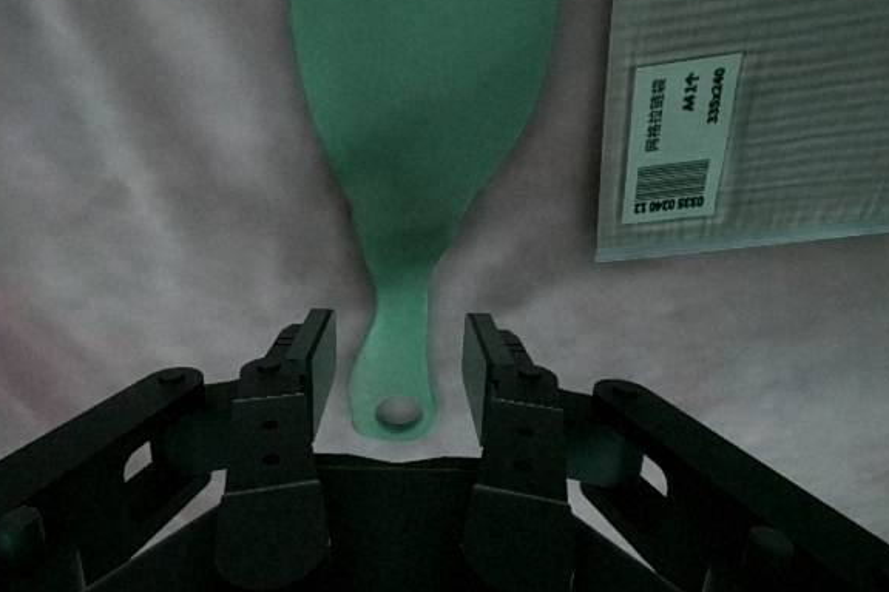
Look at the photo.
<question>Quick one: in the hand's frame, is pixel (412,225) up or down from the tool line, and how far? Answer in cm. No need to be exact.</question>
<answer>up by 4cm</answer>
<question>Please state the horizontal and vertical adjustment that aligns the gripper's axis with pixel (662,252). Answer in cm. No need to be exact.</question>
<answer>right by 8cm, up by 3cm</answer>
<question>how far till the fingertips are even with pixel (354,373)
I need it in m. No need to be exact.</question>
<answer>roughly 0.03m</answer>
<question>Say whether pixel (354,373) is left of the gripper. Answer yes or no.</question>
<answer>yes</answer>
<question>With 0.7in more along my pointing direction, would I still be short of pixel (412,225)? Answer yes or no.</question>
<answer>no</answer>
